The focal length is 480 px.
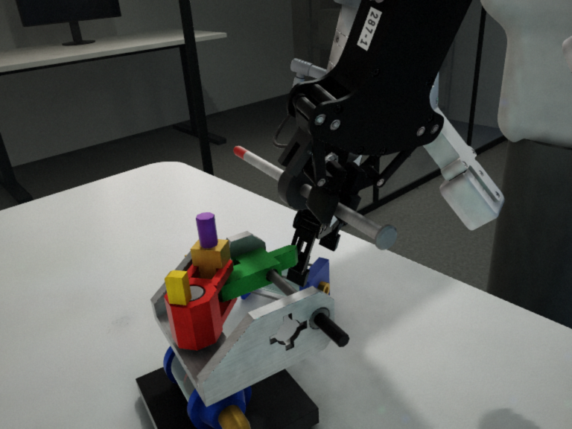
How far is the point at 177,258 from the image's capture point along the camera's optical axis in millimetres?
613

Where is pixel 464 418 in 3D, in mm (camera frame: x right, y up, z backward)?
(138, -157, -374)

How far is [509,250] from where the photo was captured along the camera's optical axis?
711mm

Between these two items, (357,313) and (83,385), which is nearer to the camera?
(83,385)

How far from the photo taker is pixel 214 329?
340mm

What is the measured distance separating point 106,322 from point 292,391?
22.9 cm

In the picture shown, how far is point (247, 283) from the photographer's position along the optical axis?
378 mm

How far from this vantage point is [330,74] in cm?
24.4

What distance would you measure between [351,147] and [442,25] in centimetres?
7.1

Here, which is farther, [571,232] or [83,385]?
[571,232]

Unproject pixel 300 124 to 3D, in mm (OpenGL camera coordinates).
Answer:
(7, 46, -247)

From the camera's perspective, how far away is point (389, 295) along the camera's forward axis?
51.9 centimetres

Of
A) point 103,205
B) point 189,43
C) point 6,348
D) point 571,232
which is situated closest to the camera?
point 6,348

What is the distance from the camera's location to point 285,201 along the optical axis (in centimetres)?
31.2

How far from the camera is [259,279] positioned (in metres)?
0.383

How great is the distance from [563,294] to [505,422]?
388 millimetres

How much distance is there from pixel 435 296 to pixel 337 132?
12.97 inches
